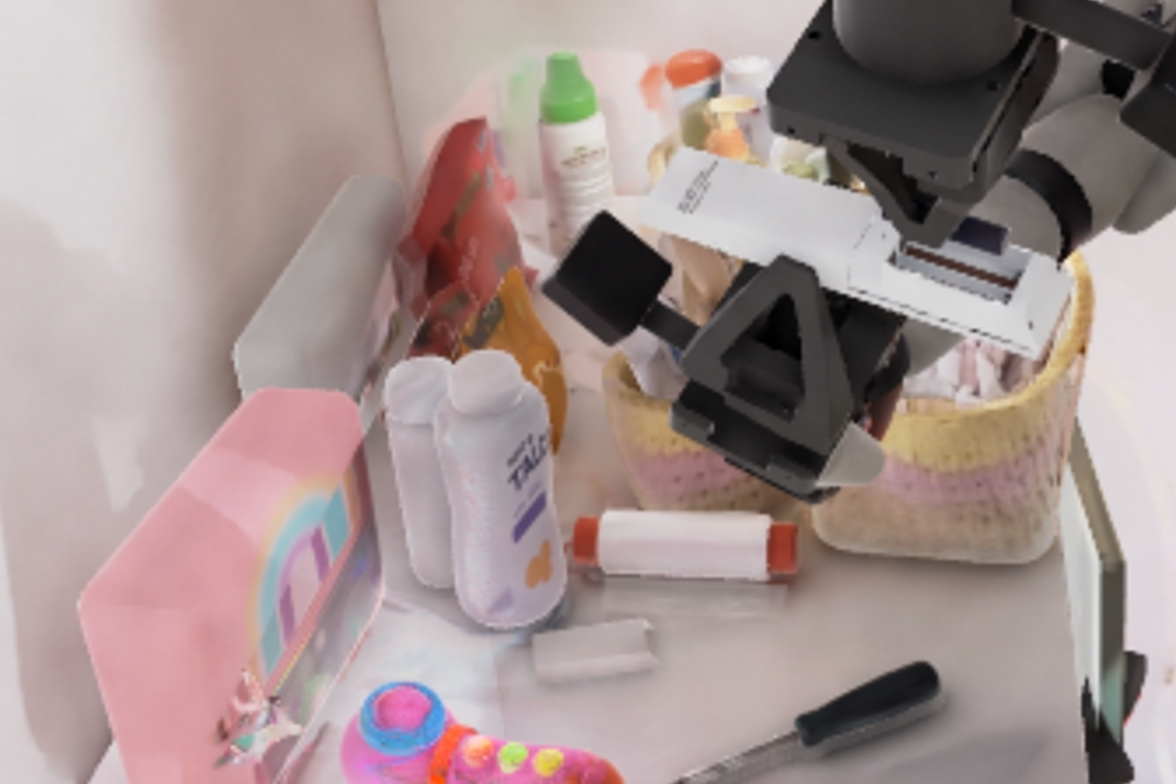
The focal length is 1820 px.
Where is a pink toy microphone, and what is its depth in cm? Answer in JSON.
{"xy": [407, 726], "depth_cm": 89.3}
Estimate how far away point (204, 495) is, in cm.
93.7
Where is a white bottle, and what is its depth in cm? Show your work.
Position in the image: (519, 533)
Opposite edges: (451, 512), (552, 500)
Apparent size = sqrt((552 - 451)^2 + (512 - 500)^2) = 102 px
True size: about 5.7 cm
Depth = focal length * true size / apparent size = 1820 * 5.7 / 102 = 101.7 cm
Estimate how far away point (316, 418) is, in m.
0.997
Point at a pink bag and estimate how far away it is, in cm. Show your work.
Position in the image: (211, 659)
Opposite edges: (126, 779), (349, 396)
Apparent size = sqrt((349 - 126)^2 + (779 - 396)^2) = 443 px
True size: about 22.9 cm
Depth = focal length * true size / apparent size = 1820 * 22.9 / 443 = 94.1 cm
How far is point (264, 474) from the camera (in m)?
0.949
